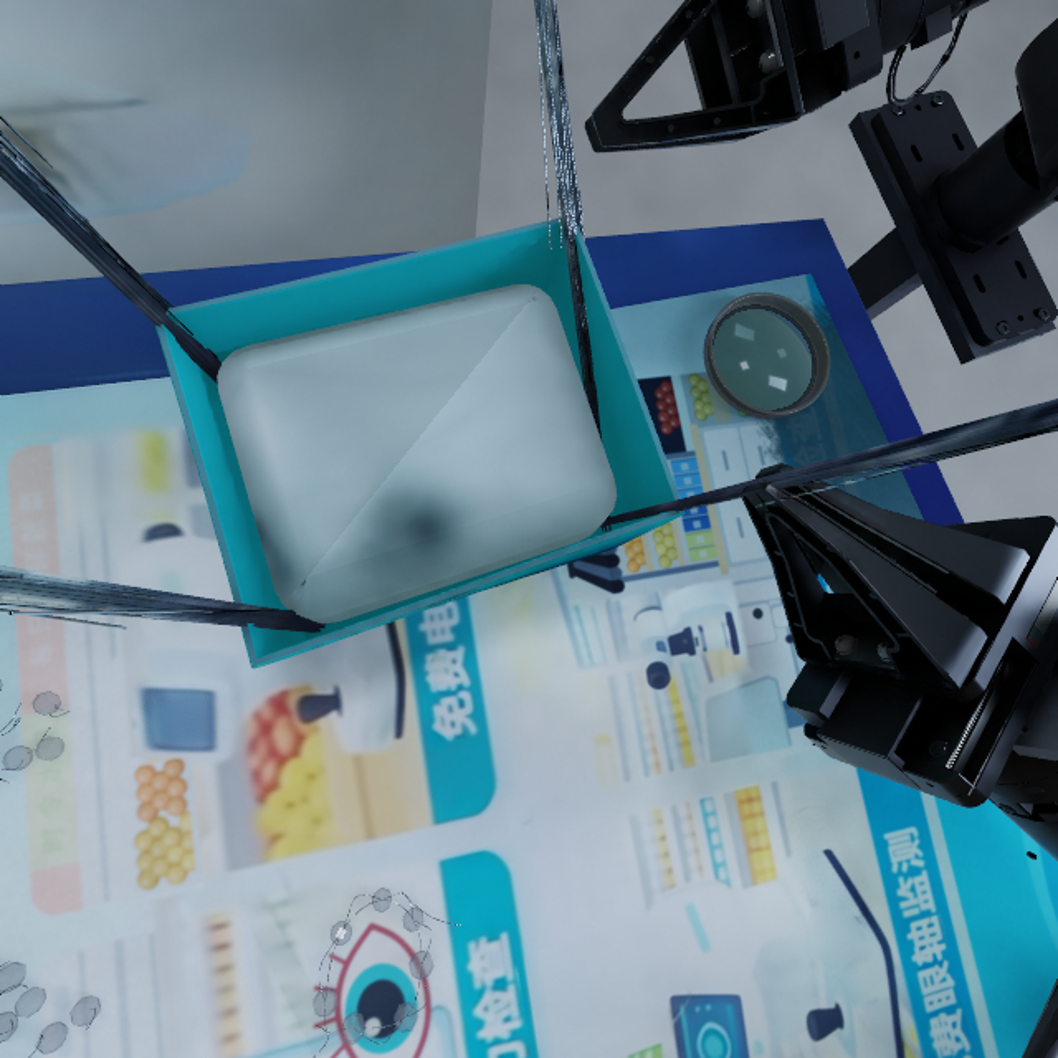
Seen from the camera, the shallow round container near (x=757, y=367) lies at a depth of 41.6 centimetres.
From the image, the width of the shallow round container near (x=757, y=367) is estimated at 9.0 centimetres.
